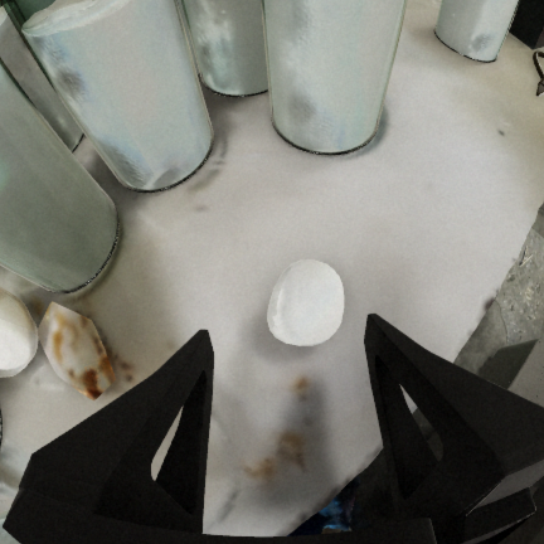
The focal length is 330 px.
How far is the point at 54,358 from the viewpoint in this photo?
14.4 cm

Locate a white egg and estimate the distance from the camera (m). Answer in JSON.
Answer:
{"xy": [307, 319], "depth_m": 0.124}

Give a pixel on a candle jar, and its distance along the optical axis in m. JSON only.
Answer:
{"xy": [81, 1], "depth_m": 0.068}

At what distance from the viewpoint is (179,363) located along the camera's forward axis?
0.284 feet

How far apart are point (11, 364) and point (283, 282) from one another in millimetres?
143

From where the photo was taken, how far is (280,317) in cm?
12.8

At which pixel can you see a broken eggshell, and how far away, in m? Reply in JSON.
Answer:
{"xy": [5, 333], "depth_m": 0.118}

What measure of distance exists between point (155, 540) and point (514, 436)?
2.29 inches

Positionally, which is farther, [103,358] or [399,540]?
[103,358]

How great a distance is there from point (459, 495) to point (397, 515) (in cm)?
4.5

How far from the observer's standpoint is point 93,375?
0.141m

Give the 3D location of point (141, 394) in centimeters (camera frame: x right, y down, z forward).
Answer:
(-3.1, 2.9, 7.0)

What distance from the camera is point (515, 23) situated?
0.715 ft

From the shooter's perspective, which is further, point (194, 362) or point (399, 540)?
point (194, 362)

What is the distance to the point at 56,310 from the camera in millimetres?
156

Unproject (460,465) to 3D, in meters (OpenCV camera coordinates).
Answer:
(0.035, 0.037, 0.047)

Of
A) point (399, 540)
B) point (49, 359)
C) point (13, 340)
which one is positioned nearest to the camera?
point (399, 540)

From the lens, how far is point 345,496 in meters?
0.684

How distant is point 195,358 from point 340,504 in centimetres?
82.6

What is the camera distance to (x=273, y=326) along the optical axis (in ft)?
0.432
